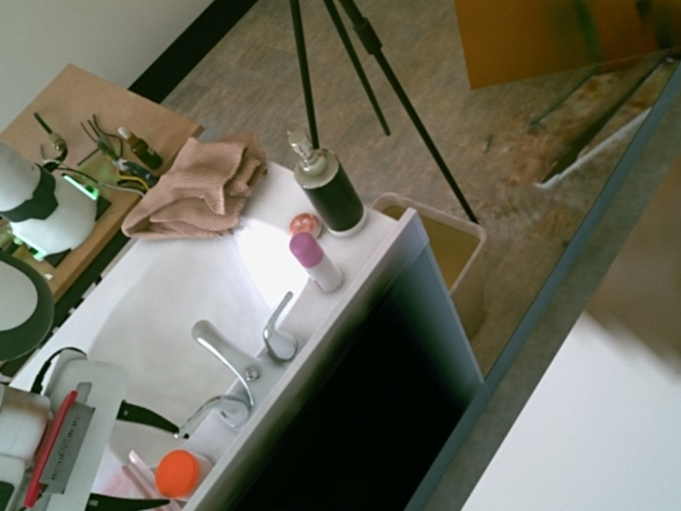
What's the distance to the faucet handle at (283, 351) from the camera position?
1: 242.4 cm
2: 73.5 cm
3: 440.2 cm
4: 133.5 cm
2
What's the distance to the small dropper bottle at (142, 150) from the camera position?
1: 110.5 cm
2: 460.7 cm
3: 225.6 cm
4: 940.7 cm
1
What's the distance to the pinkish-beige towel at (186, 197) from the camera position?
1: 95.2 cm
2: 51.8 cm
1
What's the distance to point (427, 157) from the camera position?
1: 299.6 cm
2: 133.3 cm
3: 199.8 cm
3
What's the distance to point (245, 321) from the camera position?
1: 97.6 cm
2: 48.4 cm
1
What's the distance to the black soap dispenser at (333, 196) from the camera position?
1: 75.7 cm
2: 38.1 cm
1
